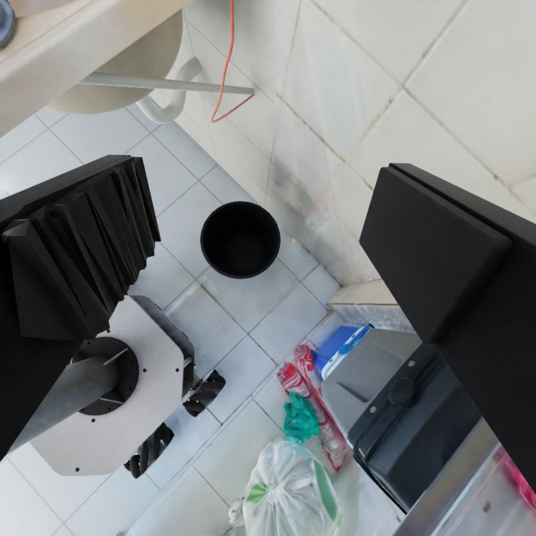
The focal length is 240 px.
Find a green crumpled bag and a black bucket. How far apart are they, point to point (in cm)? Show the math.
Green crumpled bag: pixel (301, 421), depth ≈ 96.2 cm
Black bucket: pixel (252, 246), depth ≈ 123.6 cm
Offset across the image ≈ 74.8 cm
Depth offset = 123.6 − 96.2 = 27.4 cm
Distance = √(offset across the image² + depth offset²) = √(74.8² + 27.4²) = 79.7 cm
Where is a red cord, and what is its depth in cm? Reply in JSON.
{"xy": [218, 105], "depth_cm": 44.2}
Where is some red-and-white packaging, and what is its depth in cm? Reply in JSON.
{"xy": [303, 389], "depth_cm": 101.9}
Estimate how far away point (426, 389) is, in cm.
43.5
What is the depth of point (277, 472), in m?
0.878
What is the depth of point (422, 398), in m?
0.426
